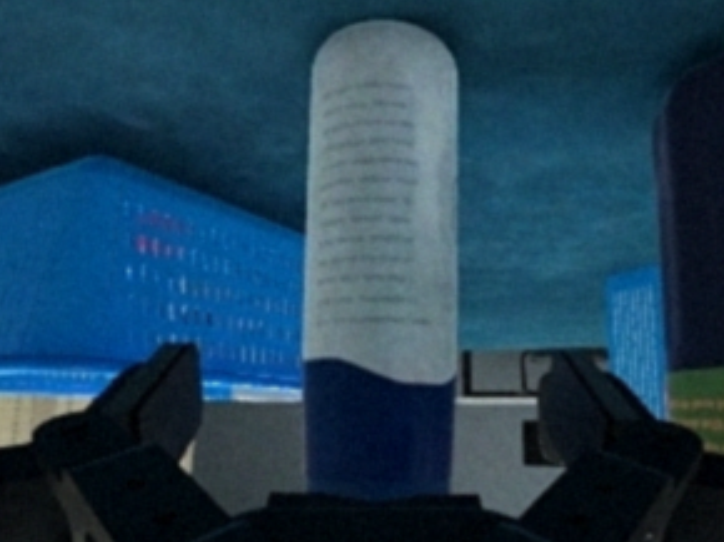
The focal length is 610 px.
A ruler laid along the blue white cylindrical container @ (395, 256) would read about 0.138 m.
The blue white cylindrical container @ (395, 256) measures 0.047 m across.
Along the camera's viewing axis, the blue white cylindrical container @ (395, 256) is 0.175 m out.
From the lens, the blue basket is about 0.273 m away.
